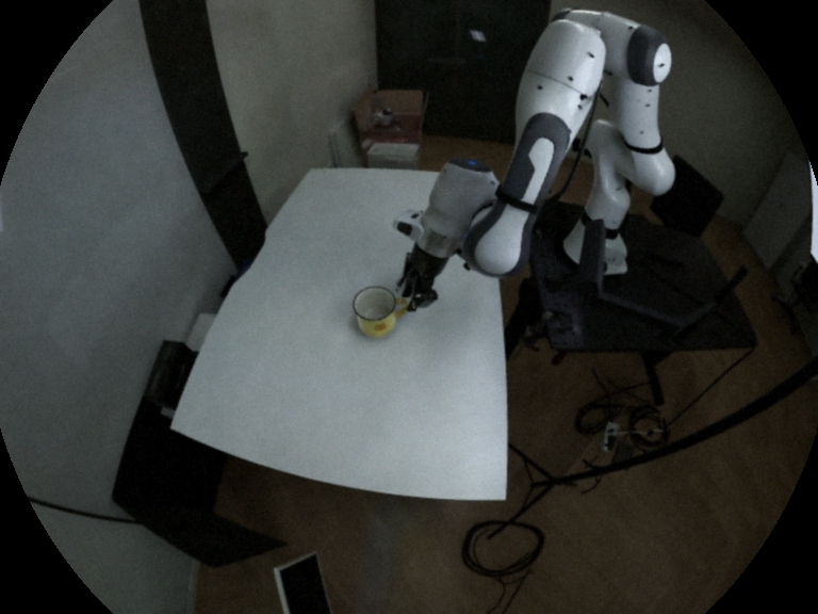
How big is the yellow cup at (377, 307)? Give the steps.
Physical span ≈ 10.8 cm
Endpoints: (361, 328), (390, 292)
Apparent span = √((390 - 361)² + (328 - 292)²) = 46 px
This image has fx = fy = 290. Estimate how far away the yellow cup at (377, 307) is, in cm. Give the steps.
Distance = focal length × physical span / apparent span = 290 × 10.8 / 46 = 68.1 cm
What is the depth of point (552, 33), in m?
0.23
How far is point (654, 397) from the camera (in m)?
1.25
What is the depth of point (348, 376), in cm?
63.8
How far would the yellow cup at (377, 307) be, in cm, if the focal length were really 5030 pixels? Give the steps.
Distance = focal length × physical span / apparent span = 5030 × 10.8 / 46 = 1181.0 cm
